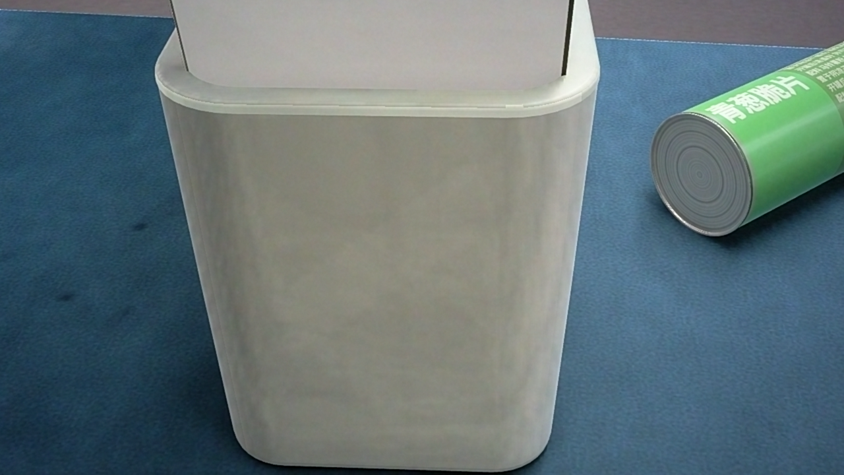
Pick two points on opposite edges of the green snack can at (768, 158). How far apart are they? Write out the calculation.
Real size ≈ 6.3 cm
Edges: (738, 87), (787, 201)
Size in the image = √((787 − 738)² + (201 − 87)²) = 124 px
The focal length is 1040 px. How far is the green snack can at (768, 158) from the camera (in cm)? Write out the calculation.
Distance = focal length × real size / size in the image = 1040 × 6.3 / 124 = 52.8 cm
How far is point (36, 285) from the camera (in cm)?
51.3
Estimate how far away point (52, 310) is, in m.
0.497
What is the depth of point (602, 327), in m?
0.482
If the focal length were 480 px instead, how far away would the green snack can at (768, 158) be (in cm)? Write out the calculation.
Distance = focal length × real size / size in the image = 480 × 6.3 / 124 = 24.4 cm
